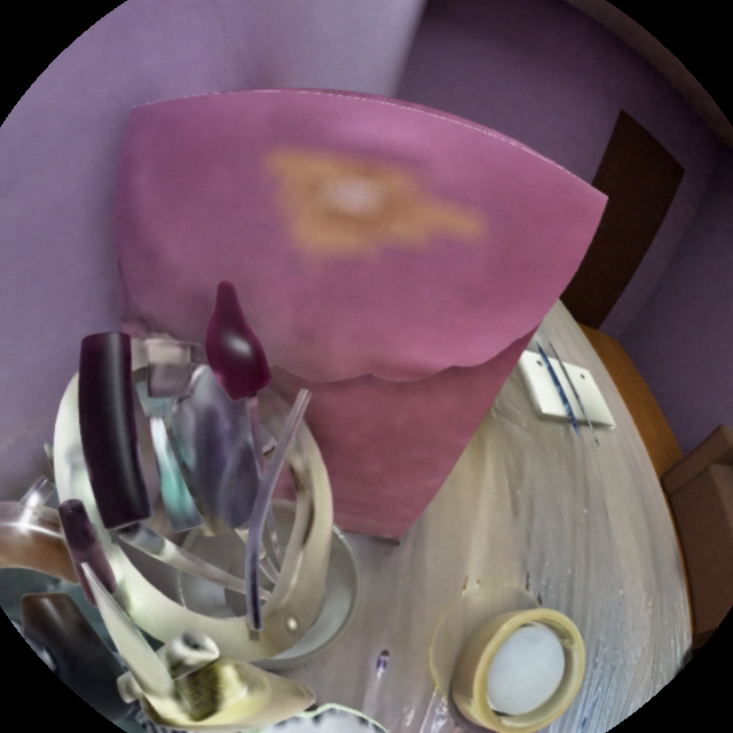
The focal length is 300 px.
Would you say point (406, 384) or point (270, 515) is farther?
point (406, 384)

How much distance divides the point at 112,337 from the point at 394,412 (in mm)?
95

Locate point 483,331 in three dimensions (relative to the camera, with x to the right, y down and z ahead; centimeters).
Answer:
(3.5, -1.0, 8.5)

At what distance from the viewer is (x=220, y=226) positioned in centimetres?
7.2

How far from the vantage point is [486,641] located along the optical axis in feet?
0.368

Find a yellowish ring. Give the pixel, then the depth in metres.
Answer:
(469,672), 0.099 metres

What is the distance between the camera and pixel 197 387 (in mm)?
78

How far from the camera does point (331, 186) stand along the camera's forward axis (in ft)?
0.222

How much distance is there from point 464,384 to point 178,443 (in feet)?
0.308

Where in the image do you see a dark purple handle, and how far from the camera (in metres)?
(112,456), 0.043 metres

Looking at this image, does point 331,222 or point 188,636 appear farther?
point 331,222

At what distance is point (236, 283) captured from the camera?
0.080 meters

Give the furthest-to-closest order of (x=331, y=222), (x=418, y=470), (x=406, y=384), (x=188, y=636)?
(x=418, y=470), (x=406, y=384), (x=331, y=222), (x=188, y=636)

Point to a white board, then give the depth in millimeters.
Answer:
(542,380), 325 millimeters

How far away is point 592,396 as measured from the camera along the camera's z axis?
332 millimetres

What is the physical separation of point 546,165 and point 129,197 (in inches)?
5.02

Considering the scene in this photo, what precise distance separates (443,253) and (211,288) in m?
0.068

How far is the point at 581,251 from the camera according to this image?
7.1 cm

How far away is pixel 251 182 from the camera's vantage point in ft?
0.220

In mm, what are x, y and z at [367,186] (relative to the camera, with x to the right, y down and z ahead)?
(0, -46, 67)
